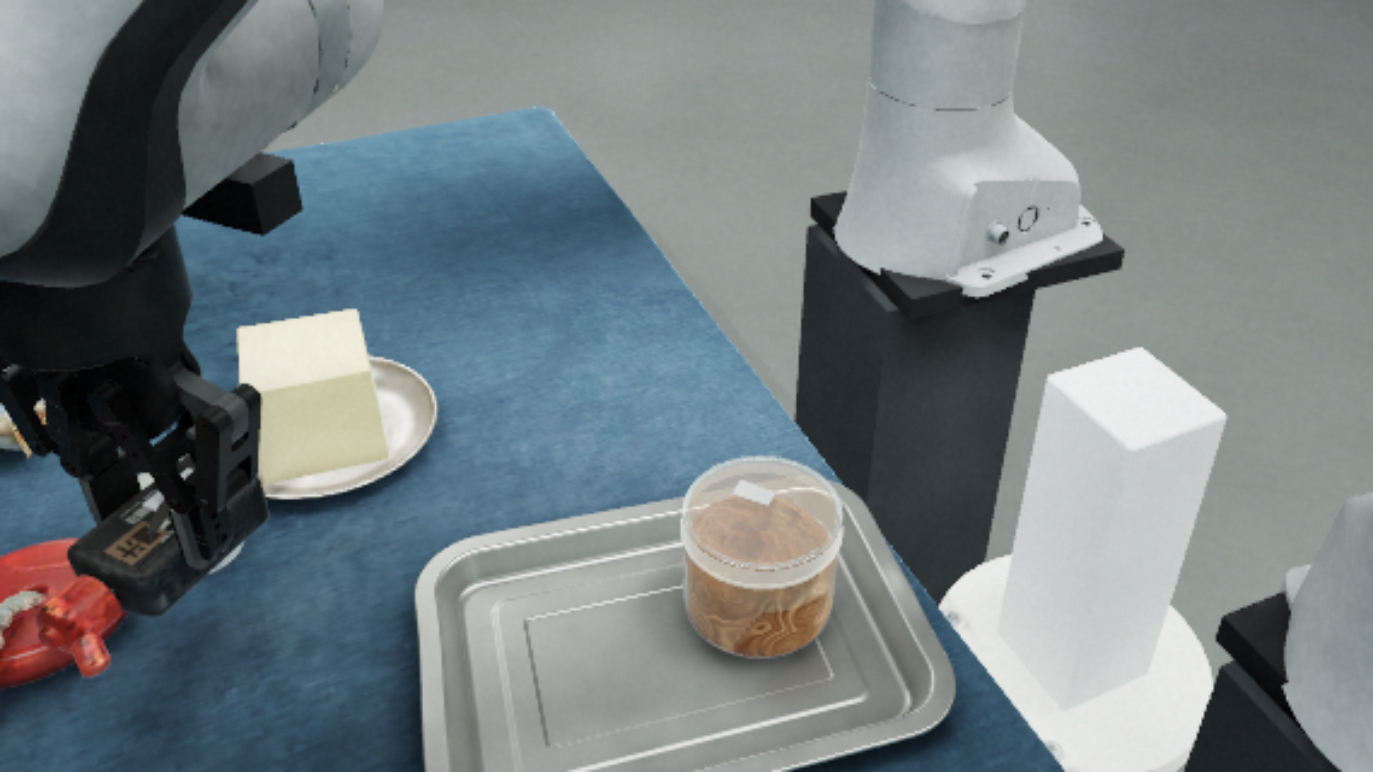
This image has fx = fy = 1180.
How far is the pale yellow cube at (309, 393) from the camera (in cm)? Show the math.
Real size: about 9.7 cm
Edge pixels: (293, 318), (326, 472)
Size in the image = sqrt((326 - 293)^2 + (472 - 318)^2) = 157 px
Distance from the camera = focal length * real size / size in the image = 1180 * 9.7 / 157 = 72.9 cm
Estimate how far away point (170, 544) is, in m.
0.533
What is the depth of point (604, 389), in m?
0.803
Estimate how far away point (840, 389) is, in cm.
101.1
